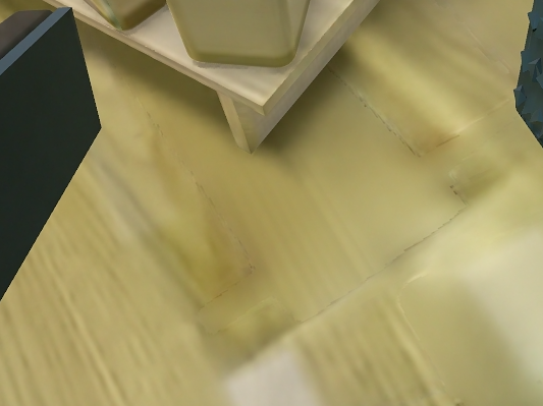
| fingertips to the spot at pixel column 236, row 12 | 0.12 m |
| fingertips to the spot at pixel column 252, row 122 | 0.16 m |
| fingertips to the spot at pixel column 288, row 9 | 0.12 m |
